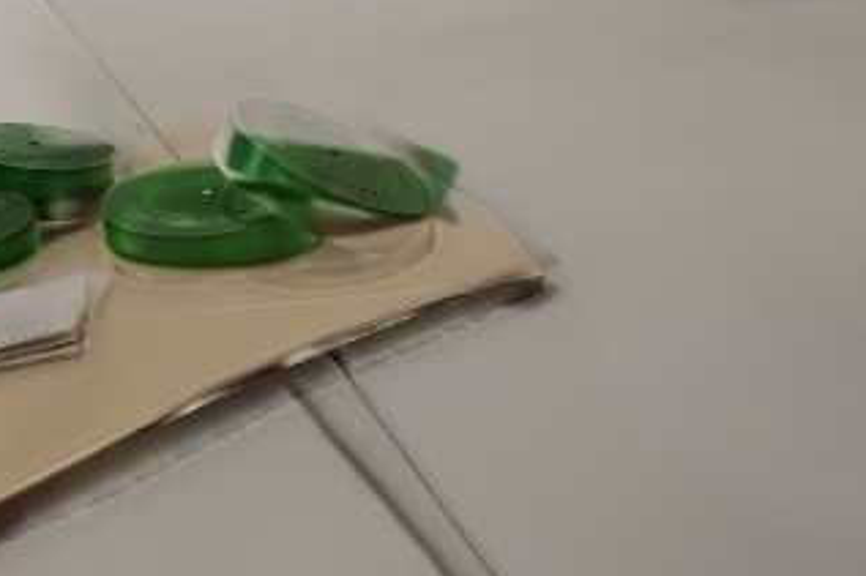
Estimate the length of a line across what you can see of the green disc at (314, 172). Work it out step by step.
True size ≈ 7.7 cm
Edge pixels: (221, 126), (421, 226)
Size in pixels = sqrt((421 - 221)^2 + (226 - 126)^2) = 224 px
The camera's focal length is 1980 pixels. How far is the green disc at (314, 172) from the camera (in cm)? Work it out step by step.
Depth = focal length * true size / size in pixels = 1980 * 7.7 / 224 = 68.1 cm
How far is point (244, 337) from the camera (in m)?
0.621
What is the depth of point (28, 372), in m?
0.619
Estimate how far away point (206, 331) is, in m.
0.630
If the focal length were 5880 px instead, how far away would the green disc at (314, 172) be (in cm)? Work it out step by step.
Depth = focal length * true size / size in pixels = 5880 * 7.7 / 224 = 202.1 cm
